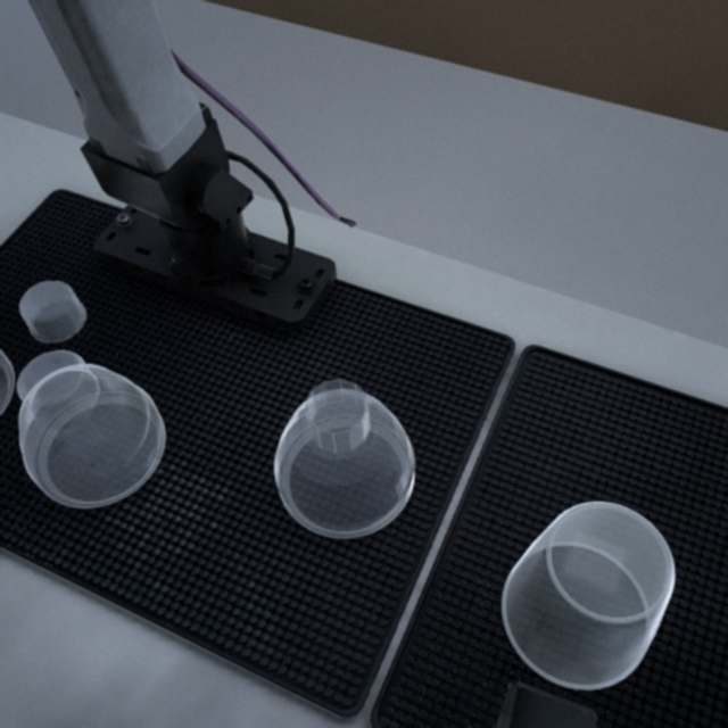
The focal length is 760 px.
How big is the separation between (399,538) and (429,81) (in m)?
1.806

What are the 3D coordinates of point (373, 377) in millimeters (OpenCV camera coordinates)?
(7, 10, 576)

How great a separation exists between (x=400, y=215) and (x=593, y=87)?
0.654 metres

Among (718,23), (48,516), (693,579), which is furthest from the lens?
(718,23)

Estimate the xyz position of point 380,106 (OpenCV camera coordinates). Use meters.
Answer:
(0.044, -0.682, 2.021)

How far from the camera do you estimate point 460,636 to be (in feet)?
1.534

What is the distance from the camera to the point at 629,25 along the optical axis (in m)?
1.813

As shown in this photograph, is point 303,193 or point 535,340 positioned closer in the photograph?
point 535,340

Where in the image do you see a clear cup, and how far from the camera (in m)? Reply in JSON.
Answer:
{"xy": [595, 604], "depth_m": 0.382}

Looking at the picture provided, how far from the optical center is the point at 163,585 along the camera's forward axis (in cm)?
49.3

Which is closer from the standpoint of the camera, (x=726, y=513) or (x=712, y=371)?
(x=726, y=513)

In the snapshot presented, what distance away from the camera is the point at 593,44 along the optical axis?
1891 millimetres

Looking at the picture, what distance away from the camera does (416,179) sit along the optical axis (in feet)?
6.102

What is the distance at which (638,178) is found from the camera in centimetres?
183.1

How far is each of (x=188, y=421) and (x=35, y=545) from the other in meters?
0.131

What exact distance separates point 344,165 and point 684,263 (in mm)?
831

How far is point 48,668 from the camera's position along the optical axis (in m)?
0.475

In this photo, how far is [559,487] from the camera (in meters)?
0.520
